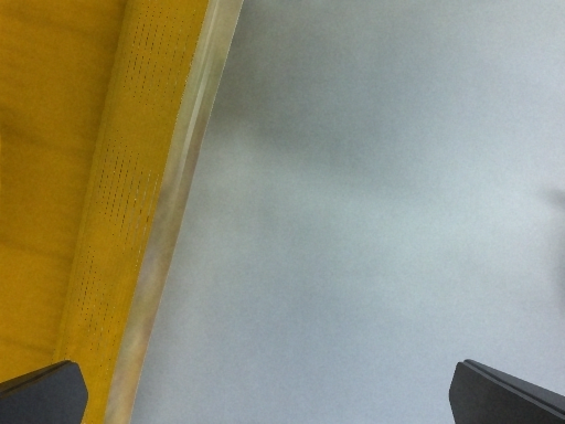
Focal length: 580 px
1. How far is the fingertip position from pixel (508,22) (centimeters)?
16.7cm.
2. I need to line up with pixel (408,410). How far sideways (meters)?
Right: 0.060m.
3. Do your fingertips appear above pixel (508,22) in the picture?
No.
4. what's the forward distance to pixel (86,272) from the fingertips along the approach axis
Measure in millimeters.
90mm.
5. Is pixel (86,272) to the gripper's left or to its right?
Left.
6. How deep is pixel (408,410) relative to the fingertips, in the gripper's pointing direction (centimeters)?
8.2cm.
